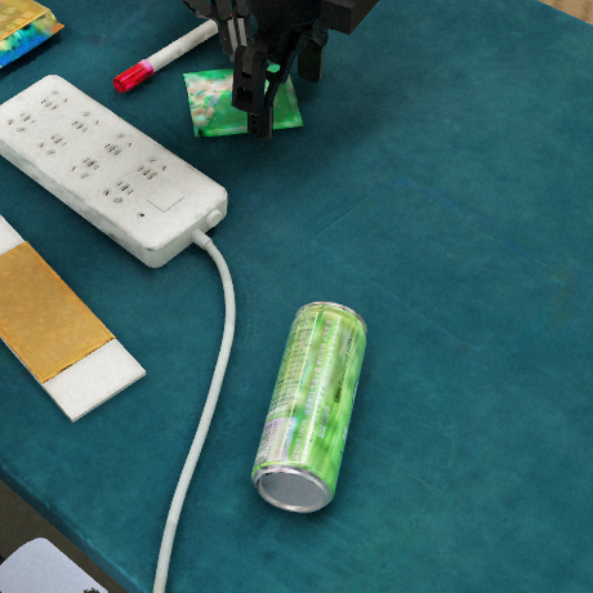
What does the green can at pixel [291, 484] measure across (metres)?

Approximately 0.055 metres

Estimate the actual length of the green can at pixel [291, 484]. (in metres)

Approximately 0.153 metres

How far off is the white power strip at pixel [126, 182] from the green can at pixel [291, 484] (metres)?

Approximately 0.312 metres

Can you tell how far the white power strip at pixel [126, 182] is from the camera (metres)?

Approximately 1.081 metres

